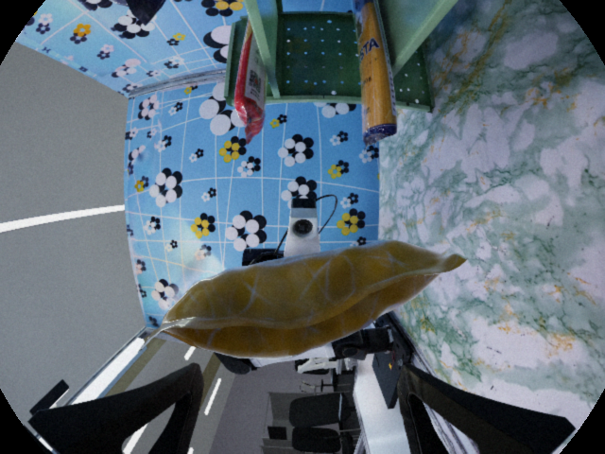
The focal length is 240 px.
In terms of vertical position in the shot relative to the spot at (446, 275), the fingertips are further down.
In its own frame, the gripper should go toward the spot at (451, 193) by 231 mm to the right and 80 mm up.
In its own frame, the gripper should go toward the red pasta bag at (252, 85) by 52 mm to the left and 196 mm up.
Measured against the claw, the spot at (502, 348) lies right.
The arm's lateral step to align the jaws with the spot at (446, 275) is 231 mm to the right.
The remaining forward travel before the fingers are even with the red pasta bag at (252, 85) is 168 mm.
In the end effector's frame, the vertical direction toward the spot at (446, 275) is down.
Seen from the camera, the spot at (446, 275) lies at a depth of 324 mm.
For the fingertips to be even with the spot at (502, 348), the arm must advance 76 mm.
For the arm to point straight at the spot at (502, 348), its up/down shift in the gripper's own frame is 86 mm down.
